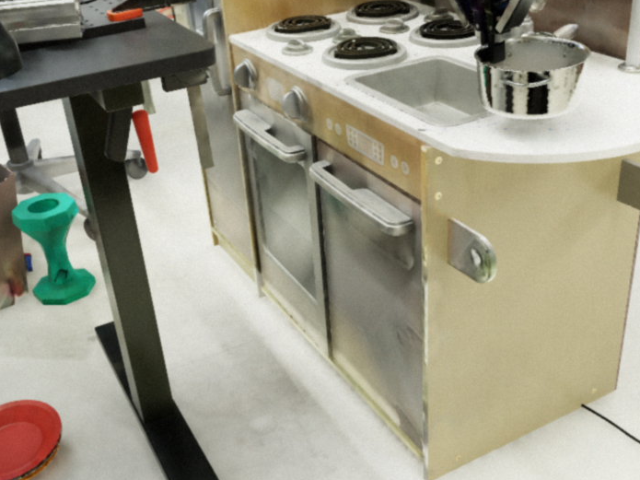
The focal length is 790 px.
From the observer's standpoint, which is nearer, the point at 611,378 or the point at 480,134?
the point at 480,134

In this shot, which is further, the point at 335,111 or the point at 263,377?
the point at 263,377

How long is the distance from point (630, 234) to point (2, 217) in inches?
48.79

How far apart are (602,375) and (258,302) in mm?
705

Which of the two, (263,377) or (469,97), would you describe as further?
(263,377)

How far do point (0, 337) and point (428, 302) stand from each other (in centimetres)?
100.2

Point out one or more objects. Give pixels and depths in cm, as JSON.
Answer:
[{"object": "plates", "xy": [28, 477], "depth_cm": 124.8}, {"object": "metal pot", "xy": [529, 64], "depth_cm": 97.4}, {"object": "green stand", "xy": [50, 228], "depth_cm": 163.6}, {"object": "red plate", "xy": [5, 431], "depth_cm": 133.8}]

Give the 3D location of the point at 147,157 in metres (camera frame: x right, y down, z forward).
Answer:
(-0.221, -0.106, 1.009)

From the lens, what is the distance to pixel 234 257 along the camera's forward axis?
183.0 centimetres

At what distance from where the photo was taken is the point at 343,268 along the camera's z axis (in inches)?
50.93

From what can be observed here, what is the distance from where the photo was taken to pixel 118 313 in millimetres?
1216

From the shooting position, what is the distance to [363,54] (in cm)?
119.3

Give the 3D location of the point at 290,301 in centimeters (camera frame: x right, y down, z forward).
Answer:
(-5.8, 12.1, 155.3)

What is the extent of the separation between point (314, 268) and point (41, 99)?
69.1 centimetres

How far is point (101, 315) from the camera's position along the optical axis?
1.679m

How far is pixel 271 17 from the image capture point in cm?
144.6

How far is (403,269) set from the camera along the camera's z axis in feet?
3.632

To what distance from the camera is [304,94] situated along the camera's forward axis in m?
1.209
